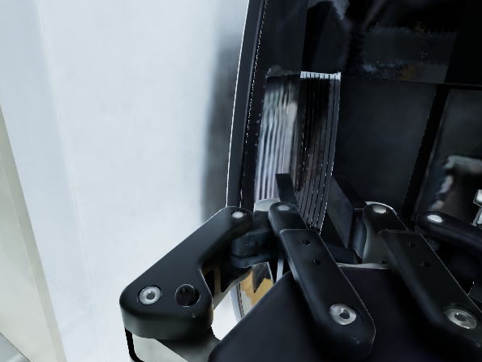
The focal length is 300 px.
Quick sanity check: is the slatted grate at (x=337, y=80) closer than 20 centimetres to the end effector tips?
Yep.
How far must the jaws travel forward to reach the level of point (x=333, y=27)? Tell me briefly.
About 7.6 centimetres along the axis.
What would it take, sideways and vertically, for the arm to point at point (x=333, y=27)? Reply in plain English.
2.5 centimetres right and 8.5 centimetres up to line up with point (x=333, y=27).
how far till the fingertips are even with point (x=449, y=179)
Tell me briefly.
About 6.5 centimetres.
Across and up/down, how far is point (x=222, y=198) from where the TCP is pointing? Tell me briefly.
Approximately 5.0 centimetres left and 3.7 centimetres down.
